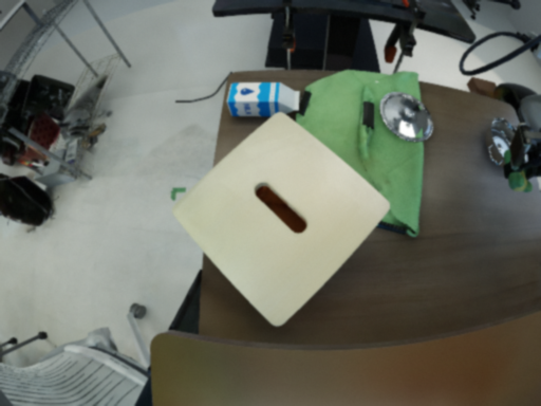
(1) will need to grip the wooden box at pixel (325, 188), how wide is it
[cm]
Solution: Close to 15.0 centimetres.
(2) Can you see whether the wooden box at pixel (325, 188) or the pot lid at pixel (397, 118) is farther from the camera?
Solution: The pot lid is further.
